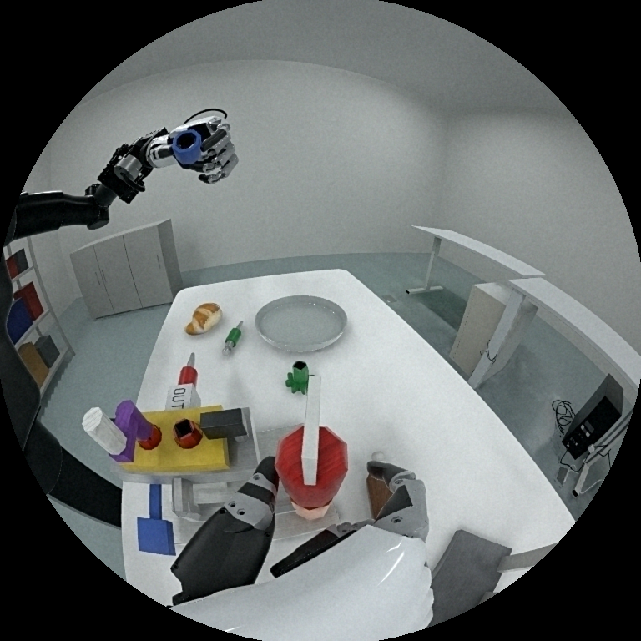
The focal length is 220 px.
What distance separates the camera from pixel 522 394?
111.7 centimetres

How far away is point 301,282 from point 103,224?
1.997 feet

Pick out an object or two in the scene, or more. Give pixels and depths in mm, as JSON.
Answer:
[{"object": "cap", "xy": [187, 144], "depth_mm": 156}, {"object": "golden brown croissant", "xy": [204, 316], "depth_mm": 427}, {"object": "crank", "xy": [127, 416], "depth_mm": 110}, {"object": "green rotor", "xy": [298, 376], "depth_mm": 317}, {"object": "red faceted cylinder", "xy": [307, 470], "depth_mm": 67}, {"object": "red rotor", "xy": [194, 435], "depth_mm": 143}]

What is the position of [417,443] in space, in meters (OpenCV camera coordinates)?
(0.132, 0.167, 0.252)

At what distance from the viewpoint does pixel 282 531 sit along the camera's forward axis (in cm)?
15.2

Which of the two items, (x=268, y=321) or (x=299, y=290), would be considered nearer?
(x=268, y=321)

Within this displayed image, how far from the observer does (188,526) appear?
5.33 inches

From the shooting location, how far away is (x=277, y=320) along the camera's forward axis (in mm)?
470

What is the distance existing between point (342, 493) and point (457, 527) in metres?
0.15

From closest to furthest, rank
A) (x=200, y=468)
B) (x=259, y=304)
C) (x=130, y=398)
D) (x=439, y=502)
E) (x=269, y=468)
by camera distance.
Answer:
(x=269, y=468)
(x=200, y=468)
(x=439, y=502)
(x=259, y=304)
(x=130, y=398)

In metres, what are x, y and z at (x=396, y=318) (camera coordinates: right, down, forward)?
(0.183, -0.005, 0.516)

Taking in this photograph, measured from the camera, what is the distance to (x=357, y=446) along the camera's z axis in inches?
10.03

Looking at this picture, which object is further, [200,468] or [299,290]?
[299,290]

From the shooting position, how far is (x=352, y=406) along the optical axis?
309 mm

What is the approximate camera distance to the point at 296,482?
0.273ft

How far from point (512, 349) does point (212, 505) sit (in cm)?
179.7

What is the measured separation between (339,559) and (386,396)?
30.7cm

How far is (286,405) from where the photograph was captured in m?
0.31
